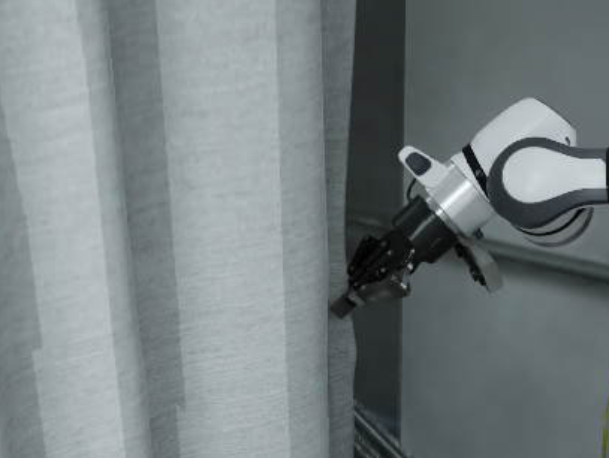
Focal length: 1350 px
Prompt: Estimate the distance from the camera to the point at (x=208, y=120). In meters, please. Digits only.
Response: 1.29

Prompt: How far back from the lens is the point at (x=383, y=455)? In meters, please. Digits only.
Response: 3.34

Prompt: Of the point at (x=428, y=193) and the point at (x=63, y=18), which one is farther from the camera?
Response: point at (x=428, y=193)

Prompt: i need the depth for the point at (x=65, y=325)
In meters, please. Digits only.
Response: 1.14

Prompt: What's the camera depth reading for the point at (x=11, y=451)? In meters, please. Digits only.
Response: 1.14

